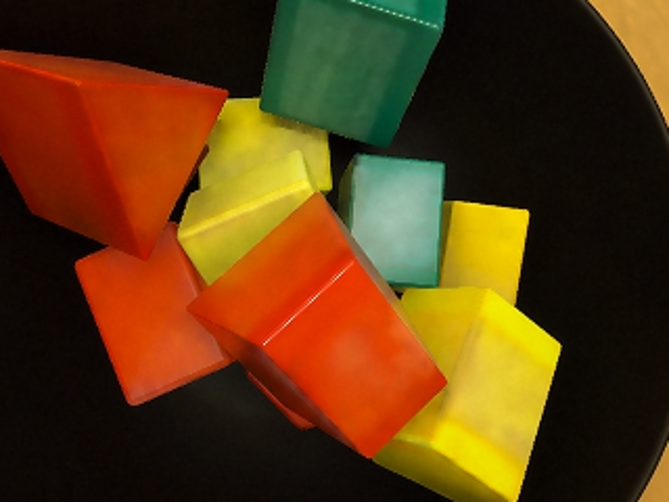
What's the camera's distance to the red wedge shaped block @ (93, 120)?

About 10.6 cm.

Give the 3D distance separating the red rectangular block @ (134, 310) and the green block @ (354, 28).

About 8.3 cm.

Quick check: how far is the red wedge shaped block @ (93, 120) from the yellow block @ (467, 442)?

About 9.9 cm.

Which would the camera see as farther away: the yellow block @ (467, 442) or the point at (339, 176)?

The point at (339, 176).

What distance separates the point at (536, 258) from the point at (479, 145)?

About 3.7 cm.

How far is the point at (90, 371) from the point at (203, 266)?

About 5.2 cm.

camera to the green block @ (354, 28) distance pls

About 13.1 cm.

